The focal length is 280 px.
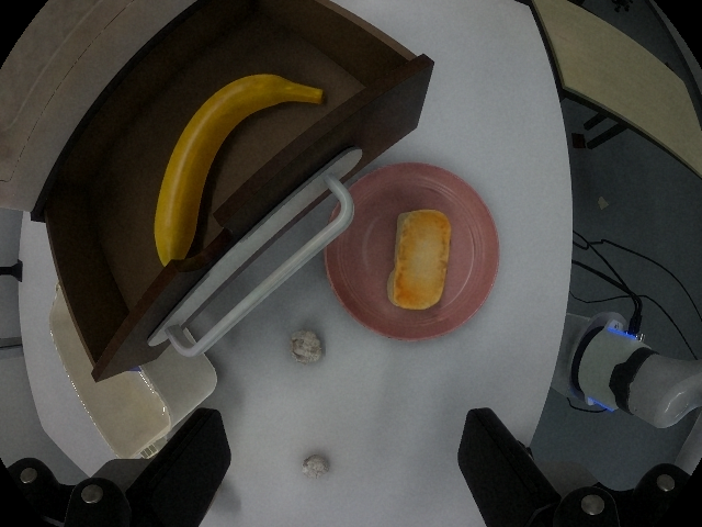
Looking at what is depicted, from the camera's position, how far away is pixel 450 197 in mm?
305

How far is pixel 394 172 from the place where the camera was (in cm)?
30.0

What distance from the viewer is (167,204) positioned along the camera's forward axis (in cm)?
17.5

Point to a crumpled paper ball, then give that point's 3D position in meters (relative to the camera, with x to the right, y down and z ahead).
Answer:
(319, 464), at (-0.042, 0.270, 0.301)

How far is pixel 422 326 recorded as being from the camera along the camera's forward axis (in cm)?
30.0

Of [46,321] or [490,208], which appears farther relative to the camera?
[46,321]

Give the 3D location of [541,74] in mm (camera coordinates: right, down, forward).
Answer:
(312, -311, 301)

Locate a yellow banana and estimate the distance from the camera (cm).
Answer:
(187, 175), 17.8 cm

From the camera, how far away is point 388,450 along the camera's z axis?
314 mm

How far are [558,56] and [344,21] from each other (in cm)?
57.5

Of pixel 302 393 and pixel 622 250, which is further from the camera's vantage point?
pixel 622 250

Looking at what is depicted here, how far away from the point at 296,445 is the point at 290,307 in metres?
0.201

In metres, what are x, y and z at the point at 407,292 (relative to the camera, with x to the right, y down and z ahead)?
(0.058, 0.030, 0.277)

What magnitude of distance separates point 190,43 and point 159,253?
23.2 centimetres

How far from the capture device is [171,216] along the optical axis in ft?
0.578

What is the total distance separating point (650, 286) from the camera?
0.929 meters

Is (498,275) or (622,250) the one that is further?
(622,250)

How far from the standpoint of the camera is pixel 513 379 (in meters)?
0.301

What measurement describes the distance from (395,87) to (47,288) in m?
0.848
